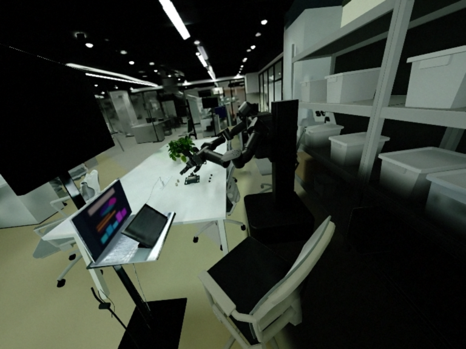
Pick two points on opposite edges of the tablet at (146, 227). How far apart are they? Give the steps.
True size ≈ 14.4 cm
Edges: (134, 217), (158, 237)
Size in the image = sqrt((158 - 134)^2 + (237 - 217)^2) = 31 px
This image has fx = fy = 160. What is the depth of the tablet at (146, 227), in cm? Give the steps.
Depth = focal length * true size / size in the image = 160 * 14.4 / 31 = 74.3 cm
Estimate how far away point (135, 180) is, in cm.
171.9
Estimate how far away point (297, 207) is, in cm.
168.0
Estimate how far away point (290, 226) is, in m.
1.495
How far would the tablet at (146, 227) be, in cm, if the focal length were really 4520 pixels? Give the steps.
Depth = focal length * true size / size in the image = 4520 * 14.4 / 31 = 2099.6 cm
